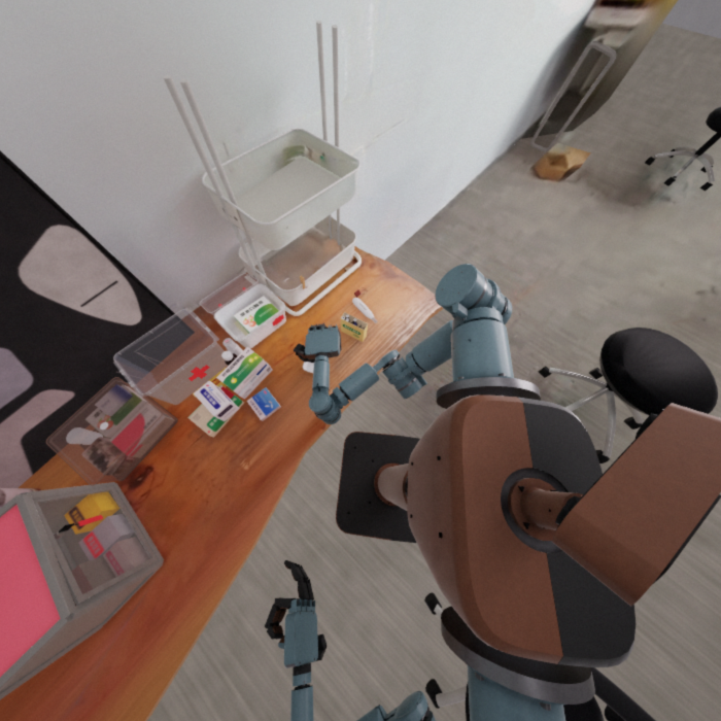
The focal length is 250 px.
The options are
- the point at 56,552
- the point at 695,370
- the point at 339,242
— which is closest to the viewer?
the point at 56,552

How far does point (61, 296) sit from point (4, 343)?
0.163 metres

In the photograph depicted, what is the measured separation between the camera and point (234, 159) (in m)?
0.786

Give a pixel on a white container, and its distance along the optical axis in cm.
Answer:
[233, 300], 91.7 cm

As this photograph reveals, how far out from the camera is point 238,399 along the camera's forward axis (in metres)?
0.818

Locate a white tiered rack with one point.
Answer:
[282, 179]

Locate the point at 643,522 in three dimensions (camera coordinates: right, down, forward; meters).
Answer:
(0.167, 0.098, 0.153)

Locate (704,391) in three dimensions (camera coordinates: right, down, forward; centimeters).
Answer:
(167.9, 16.9, 132.1)

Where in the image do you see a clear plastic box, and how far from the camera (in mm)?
(183,341), 895 mm

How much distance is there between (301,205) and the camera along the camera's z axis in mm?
716

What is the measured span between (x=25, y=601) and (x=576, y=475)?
0.979m

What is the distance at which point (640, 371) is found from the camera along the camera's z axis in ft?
4.426

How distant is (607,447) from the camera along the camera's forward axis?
1531 millimetres

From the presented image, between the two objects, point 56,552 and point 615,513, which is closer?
point 615,513

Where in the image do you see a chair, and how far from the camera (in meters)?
(685, 381), 1.340 meters

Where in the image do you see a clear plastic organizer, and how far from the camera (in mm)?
[131,458], 703 mm

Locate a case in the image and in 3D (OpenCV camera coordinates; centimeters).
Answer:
(82, 553), at (-62.8, 43.7, 50.3)

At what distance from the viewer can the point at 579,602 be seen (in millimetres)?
269

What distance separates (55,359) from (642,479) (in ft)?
3.764

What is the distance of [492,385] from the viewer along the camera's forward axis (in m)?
0.398

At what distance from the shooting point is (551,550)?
29.4 cm

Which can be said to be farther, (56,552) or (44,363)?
(44,363)

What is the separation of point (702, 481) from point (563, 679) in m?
0.282
